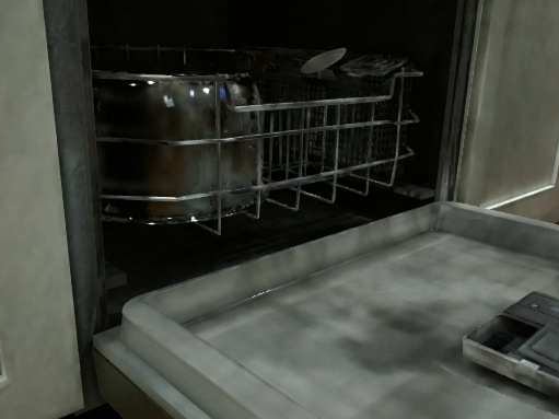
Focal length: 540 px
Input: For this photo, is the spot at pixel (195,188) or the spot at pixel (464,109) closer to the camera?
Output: The spot at pixel (195,188).
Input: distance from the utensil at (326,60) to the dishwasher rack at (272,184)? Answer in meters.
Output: About 0.310 m.
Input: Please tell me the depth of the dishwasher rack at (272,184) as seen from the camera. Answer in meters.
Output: About 0.601 m.
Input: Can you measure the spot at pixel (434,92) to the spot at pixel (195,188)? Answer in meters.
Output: About 0.441 m.
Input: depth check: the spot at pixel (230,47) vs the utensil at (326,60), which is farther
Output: The spot at pixel (230,47).
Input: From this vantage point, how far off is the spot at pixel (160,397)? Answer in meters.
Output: About 0.398 m.
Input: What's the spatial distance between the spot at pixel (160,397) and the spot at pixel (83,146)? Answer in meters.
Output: About 0.207 m.
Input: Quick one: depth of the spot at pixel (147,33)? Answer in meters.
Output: About 1.057 m.
